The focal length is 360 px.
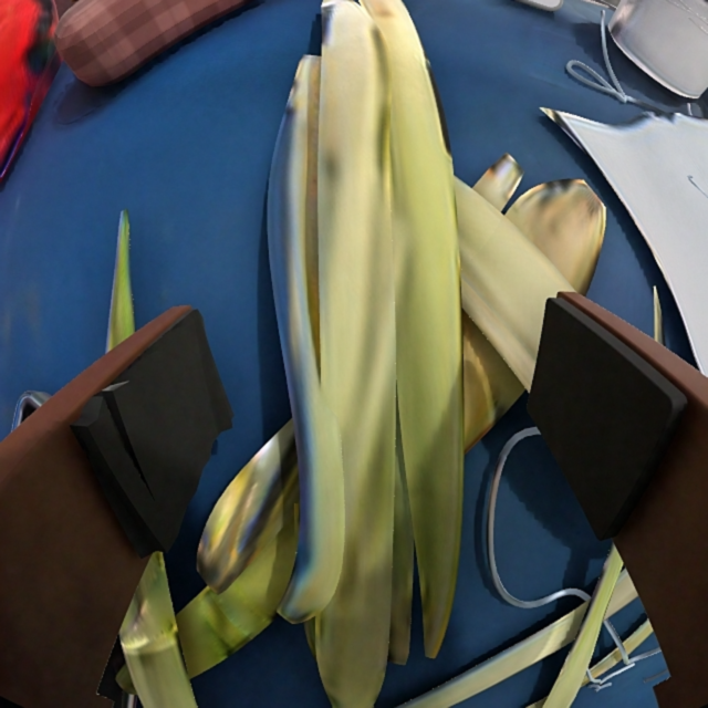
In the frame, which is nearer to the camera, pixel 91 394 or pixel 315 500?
pixel 91 394

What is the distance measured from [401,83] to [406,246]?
0.069 meters

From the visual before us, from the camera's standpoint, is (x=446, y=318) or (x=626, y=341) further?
(x=446, y=318)

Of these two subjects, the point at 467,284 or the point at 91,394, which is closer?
the point at 91,394

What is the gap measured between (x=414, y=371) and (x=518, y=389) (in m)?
0.034

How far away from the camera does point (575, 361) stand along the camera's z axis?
0.050 m

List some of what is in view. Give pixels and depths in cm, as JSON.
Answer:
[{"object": "slim palm leaf", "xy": [572, 663], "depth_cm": 7.0}]

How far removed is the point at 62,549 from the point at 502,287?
99 mm

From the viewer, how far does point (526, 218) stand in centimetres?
9.5

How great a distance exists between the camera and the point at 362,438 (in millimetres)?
71

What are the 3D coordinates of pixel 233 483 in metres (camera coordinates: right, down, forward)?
(-0.029, 0.031, 0.078)

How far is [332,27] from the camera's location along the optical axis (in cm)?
10.2

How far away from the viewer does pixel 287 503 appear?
0.259 feet

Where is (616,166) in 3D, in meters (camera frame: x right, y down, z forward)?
(0.103, -0.074, 0.101)

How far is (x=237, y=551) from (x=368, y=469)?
0.128ft

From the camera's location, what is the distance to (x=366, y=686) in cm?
6.0

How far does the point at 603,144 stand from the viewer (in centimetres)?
10.3

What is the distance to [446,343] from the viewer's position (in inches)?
3.05
